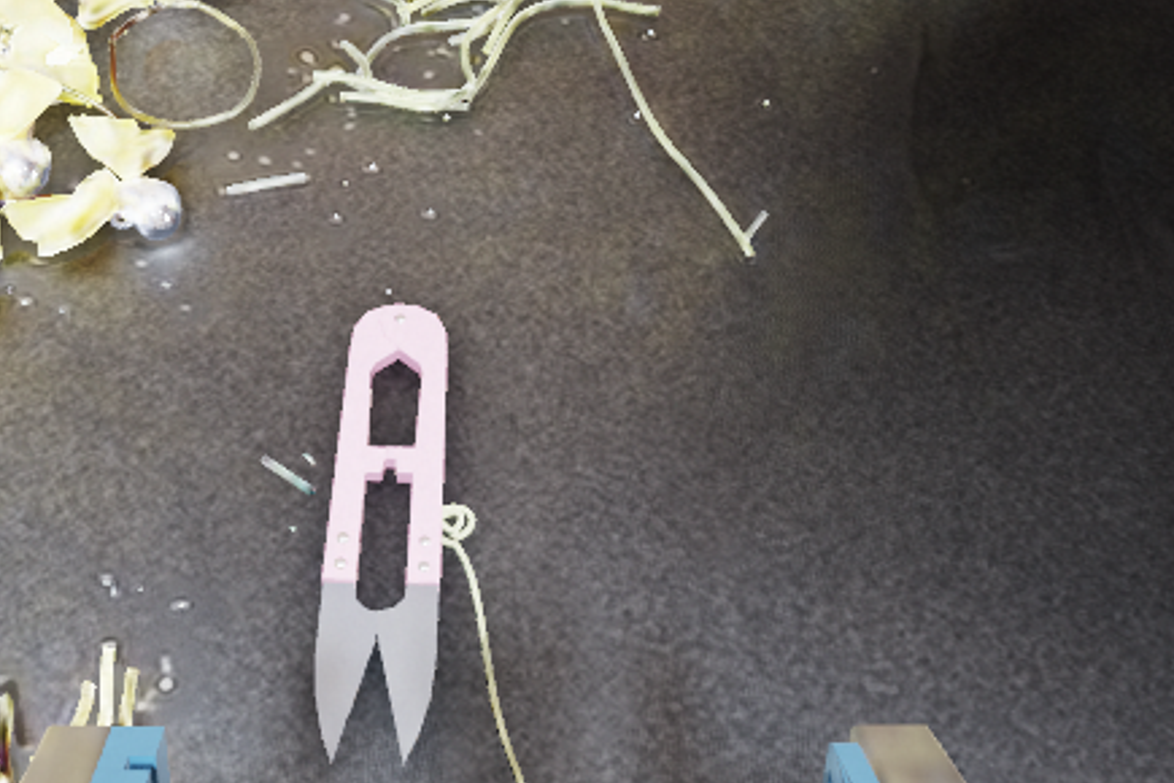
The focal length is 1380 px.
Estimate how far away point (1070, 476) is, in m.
0.30
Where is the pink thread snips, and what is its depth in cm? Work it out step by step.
Pixel: (400, 328)
Opposite edges: (326, 531), (442, 536)
Apparent size = √((442 - 326)² + (536 - 531)²) = 116 px
Real size ≈ 2.4 cm
Depth = focal length × real size / apparent size = 1380 × 2.4 / 116 = 28.6 cm
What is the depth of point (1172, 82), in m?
0.35
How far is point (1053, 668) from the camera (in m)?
0.28
